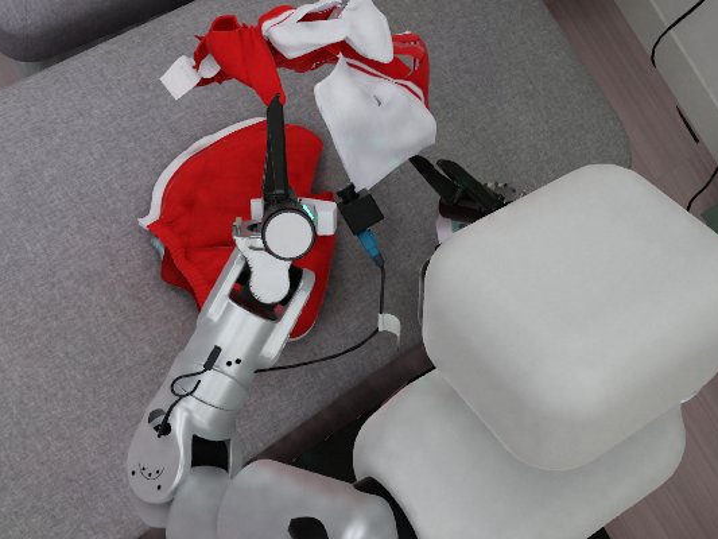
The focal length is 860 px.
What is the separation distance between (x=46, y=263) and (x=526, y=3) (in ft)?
2.63

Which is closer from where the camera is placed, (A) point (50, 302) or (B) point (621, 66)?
(A) point (50, 302)

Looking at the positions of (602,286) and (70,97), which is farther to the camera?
(70,97)

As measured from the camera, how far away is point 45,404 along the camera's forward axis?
97.6cm

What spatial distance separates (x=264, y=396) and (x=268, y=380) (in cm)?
2.0

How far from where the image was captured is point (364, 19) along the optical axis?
0.76 metres

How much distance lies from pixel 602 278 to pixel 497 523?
21.7cm

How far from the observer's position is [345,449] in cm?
127.7

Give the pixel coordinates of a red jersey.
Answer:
(237, 50)

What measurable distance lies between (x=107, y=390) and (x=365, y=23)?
0.52 m

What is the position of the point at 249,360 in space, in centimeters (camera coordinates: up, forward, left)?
(-7.9, 75.4, 9.5)

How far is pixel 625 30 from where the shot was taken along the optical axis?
181.6cm

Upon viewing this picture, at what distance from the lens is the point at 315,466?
1259 mm

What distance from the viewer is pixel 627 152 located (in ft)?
4.38

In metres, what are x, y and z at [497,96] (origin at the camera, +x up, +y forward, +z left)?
(0.247, 1.237, -0.198)

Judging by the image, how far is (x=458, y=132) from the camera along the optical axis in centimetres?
120.0

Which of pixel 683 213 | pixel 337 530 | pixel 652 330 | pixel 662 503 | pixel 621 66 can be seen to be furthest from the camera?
pixel 621 66

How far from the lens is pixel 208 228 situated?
100.5 centimetres
